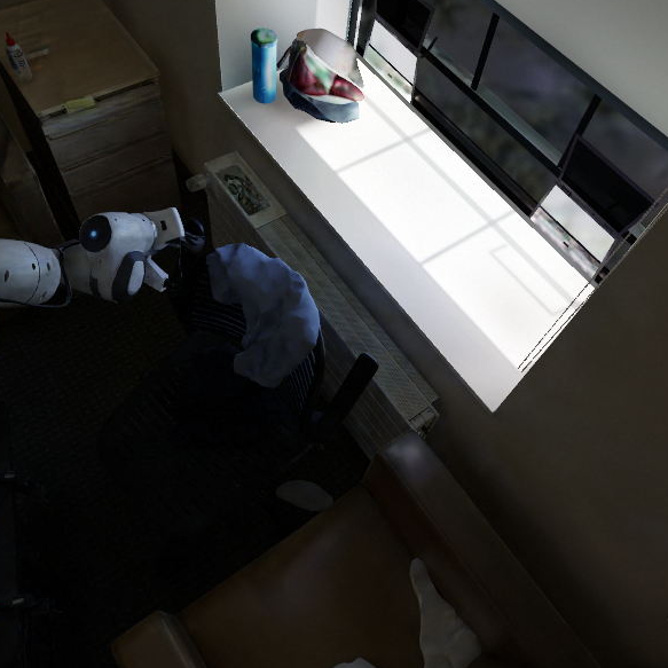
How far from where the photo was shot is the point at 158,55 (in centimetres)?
220.4

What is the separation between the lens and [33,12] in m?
2.045

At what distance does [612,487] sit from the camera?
48.80 inches

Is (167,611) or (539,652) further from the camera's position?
(167,611)

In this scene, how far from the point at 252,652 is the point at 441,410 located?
74.6cm

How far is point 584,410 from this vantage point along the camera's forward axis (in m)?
1.187

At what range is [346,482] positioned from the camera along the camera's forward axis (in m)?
2.127

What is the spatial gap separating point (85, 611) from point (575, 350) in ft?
5.225

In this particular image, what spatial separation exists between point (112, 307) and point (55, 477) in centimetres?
63.7

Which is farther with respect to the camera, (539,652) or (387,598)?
(387,598)

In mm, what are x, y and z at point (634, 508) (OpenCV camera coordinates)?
(583, 336, 1214)

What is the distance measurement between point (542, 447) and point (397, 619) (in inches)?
21.91

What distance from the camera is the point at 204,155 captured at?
91.79 inches

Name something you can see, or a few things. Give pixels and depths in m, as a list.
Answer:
- wooden cabinet [122, 139]: 2.065 m
- black office chair [297, 390]: 1.541 m
- white cloth [452, 653]: 1.496 m
- blue grey cloth [276, 304]: 1.426 m

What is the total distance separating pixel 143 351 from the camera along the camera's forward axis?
228.8 cm

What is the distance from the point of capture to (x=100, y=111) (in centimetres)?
193.0

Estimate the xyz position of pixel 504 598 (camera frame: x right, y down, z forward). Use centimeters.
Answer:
(36.4, 56.1, 135.2)
